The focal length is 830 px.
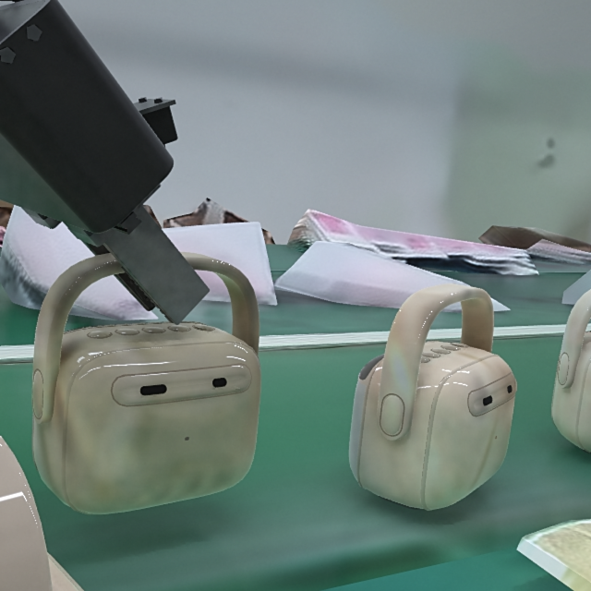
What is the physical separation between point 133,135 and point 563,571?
0.815 feet

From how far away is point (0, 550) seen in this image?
0.495 feet

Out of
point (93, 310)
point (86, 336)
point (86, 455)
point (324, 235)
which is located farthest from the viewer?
point (324, 235)

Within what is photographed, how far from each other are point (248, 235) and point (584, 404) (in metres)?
0.617

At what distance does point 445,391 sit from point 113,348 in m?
0.175

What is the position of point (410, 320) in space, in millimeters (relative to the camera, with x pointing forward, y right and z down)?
(441, 61, 13)

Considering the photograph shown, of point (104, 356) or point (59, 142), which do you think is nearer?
point (59, 142)

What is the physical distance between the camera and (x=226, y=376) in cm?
39.3

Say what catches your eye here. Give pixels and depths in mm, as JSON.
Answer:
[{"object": "white flat packet", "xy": [366, 281], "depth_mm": 1132}]

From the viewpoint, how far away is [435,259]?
151.8cm

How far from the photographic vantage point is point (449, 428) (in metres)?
0.436

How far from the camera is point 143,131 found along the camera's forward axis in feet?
1.000

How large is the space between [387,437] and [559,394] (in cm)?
20.6

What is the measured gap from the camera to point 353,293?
3.626 ft

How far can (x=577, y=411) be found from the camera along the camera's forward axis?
1.871 ft

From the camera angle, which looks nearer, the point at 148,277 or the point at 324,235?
the point at 148,277

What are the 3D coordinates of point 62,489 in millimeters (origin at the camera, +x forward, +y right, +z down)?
(373, -105, 87)

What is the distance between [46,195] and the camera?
0.314 meters
